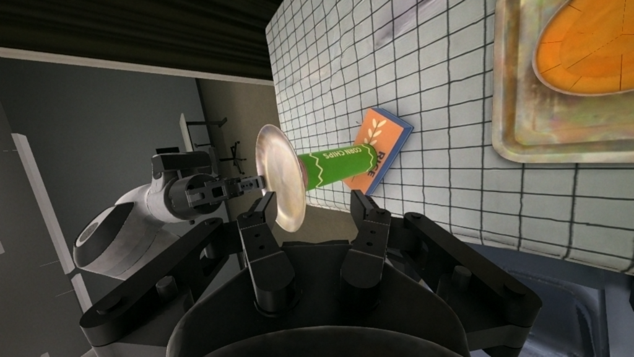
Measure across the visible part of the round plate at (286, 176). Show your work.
Actual size ~ 13.7 cm
Opposite edges: (268, 123), (294, 231)
Apparent size = sqrt((294 - 268)**2 + (231 - 123)**2) = 111 px
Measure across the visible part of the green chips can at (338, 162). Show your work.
Actual size ~ 6.4 cm
Opposite edges: (335, 148), (343, 179)
Apparent size = sqrt((343 - 335)**2 + (179 - 148)**2) = 32 px
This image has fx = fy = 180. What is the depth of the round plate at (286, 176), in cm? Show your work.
Depth = focal length * actual size / apparent size = 180 * 13.7 / 111 = 22.2 cm
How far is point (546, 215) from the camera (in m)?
0.274
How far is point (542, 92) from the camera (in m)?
0.251
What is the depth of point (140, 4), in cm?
63.4
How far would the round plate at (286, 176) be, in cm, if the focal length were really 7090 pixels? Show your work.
Depth = focal length * actual size / apparent size = 7090 * 13.7 / 111 = 875.1 cm
